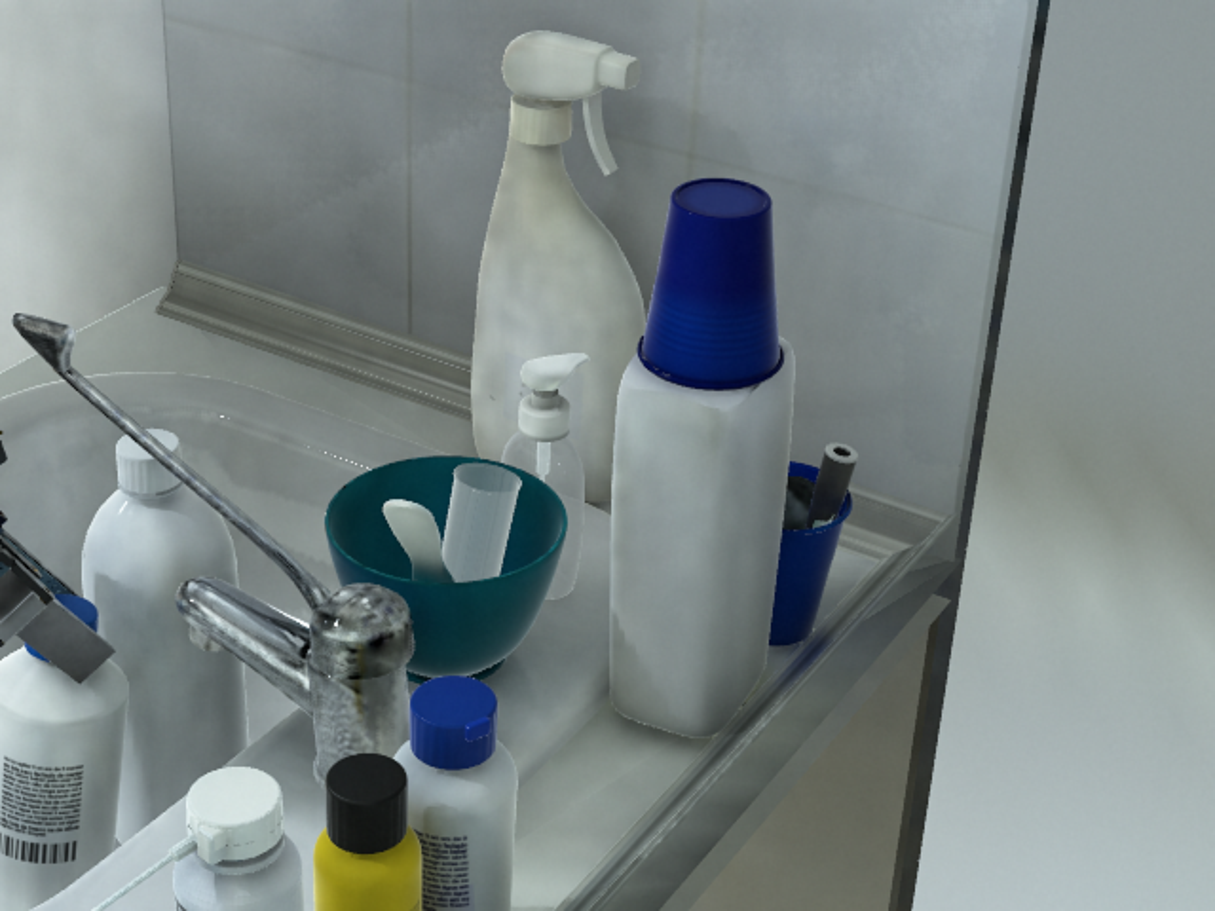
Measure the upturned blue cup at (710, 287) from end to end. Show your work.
Actual size ≈ 10.0 cm
Endpoints: (710, 178), (710, 390)
Apparent size = 390 - 178 = 212 px
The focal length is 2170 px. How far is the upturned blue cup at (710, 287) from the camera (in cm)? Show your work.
Depth = focal length · actual size / apparent size = 2170 · 10.0 / 212 = 102.4 cm
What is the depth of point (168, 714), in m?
1.15
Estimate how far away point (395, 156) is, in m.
1.37
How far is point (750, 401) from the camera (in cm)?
102.2
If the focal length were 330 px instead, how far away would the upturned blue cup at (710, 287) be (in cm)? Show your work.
Depth = focal length · actual size / apparent size = 330 · 10.0 / 212 = 15.6 cm
